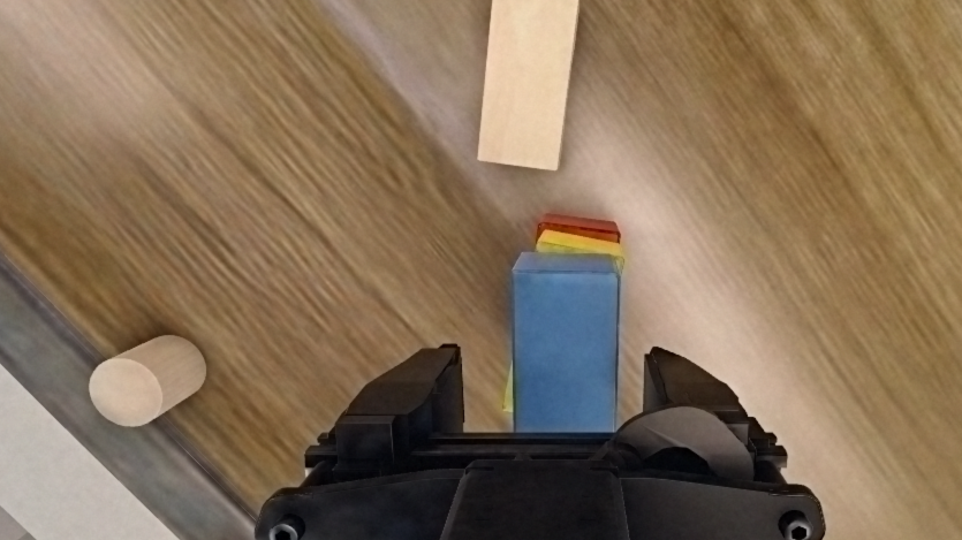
Image up/down needed from the gripper axis for the yellow block @ column 573, row 245: Up
range to the light wooden cylinder @ column 169, row 362 from gripper tips: 17.7cm
fingertip distance (the red block @ column 575, row 228): 7.1cm
the light wooden block @ column 514, row 118 L-R distance from jaws: Left: 1.5cm
